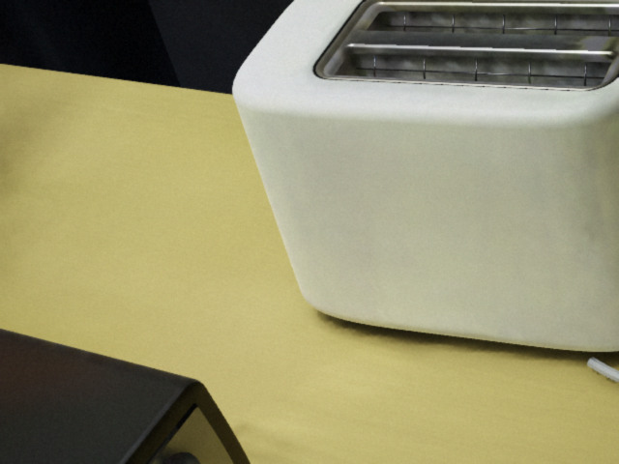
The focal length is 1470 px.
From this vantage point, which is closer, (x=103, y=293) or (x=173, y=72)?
(x=103, y=293)

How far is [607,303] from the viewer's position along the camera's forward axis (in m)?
0.744

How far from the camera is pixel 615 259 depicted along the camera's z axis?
0.725 metres

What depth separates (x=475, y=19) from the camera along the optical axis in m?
0.786

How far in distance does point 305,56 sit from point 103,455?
30.9cm

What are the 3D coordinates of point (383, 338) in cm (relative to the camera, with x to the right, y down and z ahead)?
(4.2, 6.1, 84.0)

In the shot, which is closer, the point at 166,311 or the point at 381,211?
the point at 381,211

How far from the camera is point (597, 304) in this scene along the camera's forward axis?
0.746m

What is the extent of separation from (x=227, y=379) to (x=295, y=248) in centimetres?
8.8

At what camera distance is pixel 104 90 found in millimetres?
1140

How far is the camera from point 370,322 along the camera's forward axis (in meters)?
0.829

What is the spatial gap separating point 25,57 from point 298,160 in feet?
4.707

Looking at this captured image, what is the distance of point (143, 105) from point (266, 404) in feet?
1.168

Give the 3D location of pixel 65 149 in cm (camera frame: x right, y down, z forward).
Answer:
(-18.0, -6.1, 108.8)

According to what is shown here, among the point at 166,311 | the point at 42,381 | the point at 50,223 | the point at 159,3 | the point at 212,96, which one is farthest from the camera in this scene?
the point at 159,3

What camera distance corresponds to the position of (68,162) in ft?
3.520

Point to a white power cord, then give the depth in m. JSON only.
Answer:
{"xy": [598, 367], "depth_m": 0.770}

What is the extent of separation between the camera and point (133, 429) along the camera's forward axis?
1.756 ft
